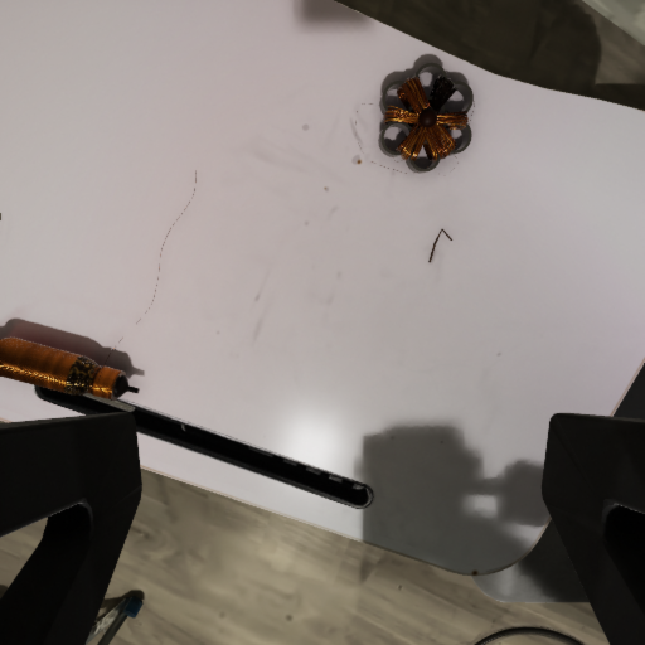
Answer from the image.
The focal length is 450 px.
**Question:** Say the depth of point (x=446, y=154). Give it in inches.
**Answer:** 11.8 inches.

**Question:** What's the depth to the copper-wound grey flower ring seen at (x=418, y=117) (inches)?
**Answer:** It's about 11.5 inches away.

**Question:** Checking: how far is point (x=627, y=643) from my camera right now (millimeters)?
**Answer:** The camera is 52 millimeters from point (x=627, y=643).

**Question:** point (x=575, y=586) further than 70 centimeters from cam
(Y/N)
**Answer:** N.

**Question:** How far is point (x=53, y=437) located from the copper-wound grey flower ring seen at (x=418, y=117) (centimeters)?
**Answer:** 29.7 centimeters or so.

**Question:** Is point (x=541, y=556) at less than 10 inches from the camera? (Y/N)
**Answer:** N.

